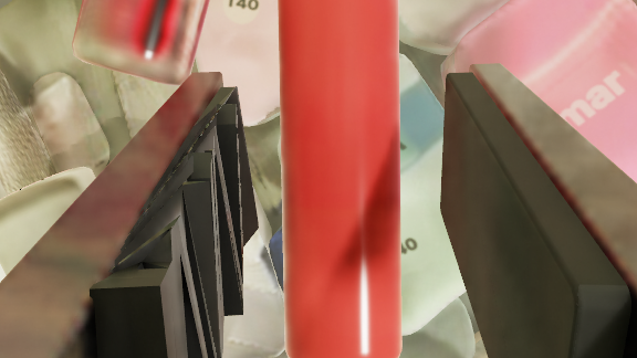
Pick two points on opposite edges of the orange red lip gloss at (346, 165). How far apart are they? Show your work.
Physical size ≈ 1.6 cm
Opposite edges: (280, 166), (400, 165)
Size in the image = √((400 − 280)² + (166 − 165)²) = 120 px
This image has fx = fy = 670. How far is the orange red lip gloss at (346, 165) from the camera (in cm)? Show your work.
Distance from the camera = focal length × physical size ÷ size in the image = 670 × 1.6 ÷ 120 = 8.9 cm
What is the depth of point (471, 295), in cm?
6.7
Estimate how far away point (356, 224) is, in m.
0.087
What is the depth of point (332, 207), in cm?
8.7
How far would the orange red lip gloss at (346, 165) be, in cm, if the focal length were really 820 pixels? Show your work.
Distance from the camera = focal length × physical size ÷ size in the image = 820 × 1.6 ÷ 120 = 10.9 cm
